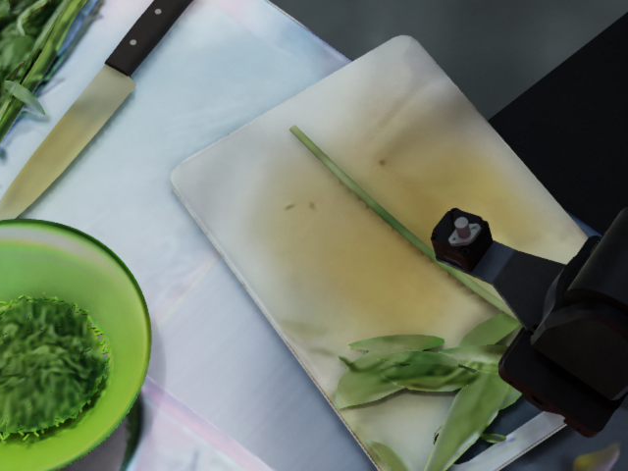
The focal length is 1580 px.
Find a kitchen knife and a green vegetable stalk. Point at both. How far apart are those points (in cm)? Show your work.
Kitchen knife: pixel (141, 43), depth ≈ 115.4 cm
Green vegetable stalk: pixel (379, 210), depth ≈ 108.0 cm
Gap across the image ≈ 20.8 cm
Depth gap = 115.4 - 108.0 = 7.4 cm
Straight-line distance = √(gap across the image² + depth gap²) = √(20.8² + 7.4²) = 22.1 cm
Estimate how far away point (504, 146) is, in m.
1.105
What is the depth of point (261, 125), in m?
1.125
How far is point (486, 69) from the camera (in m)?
2.150
